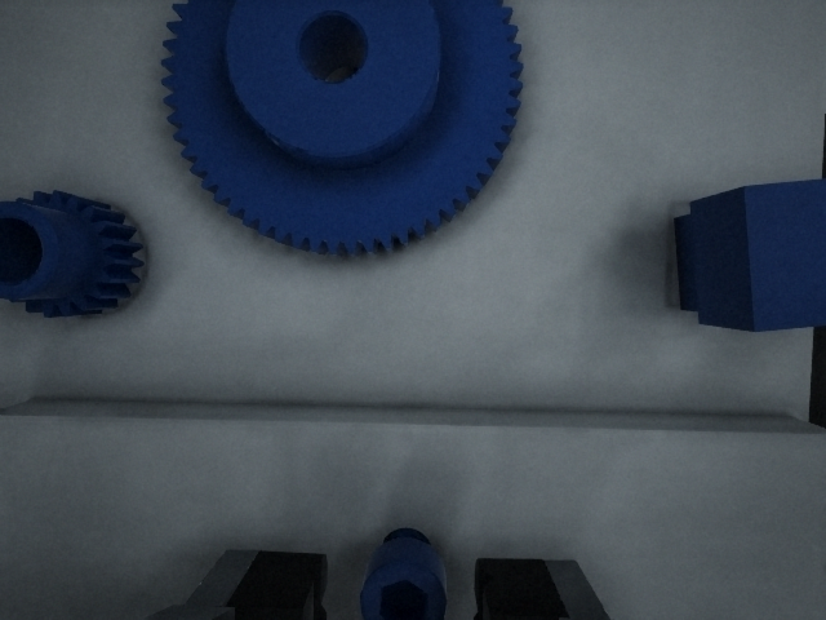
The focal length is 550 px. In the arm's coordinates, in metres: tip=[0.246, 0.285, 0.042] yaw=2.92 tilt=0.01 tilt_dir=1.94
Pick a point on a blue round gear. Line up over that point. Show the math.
Blue round gear: at (333, 175)
Going straight down, the gripper lands at: (401, 585)
Offset right in the image ~ -0.013 m
Offset up in the image ~ 0.068 m
Image right, in the arm's axes = (cos(yaw), sin(yaw)) = (cos(2.92), sin(2.92)) = (-0.976, 0.220)
Image up, in the arm's axes = (-sin(yaw), cos(yaw)) = (-0.220, -0.976)
Move = offset right * image right + offset up * image up = -0.013 * (-0.976, 0.220) + 0.068 * (-0.220, -0.976) = (-0.002, -0.069) m
Target = tip + move = (0.246, 0.285) + (-0.002, -0.069) = (0.244, 0.216) m
Distance to move = sqrt((-0.002)**2 + (-0.069)**2) = 0.069 m
Lined up before the move (within 0.02 m)? 0.069 >= 0.02, so no
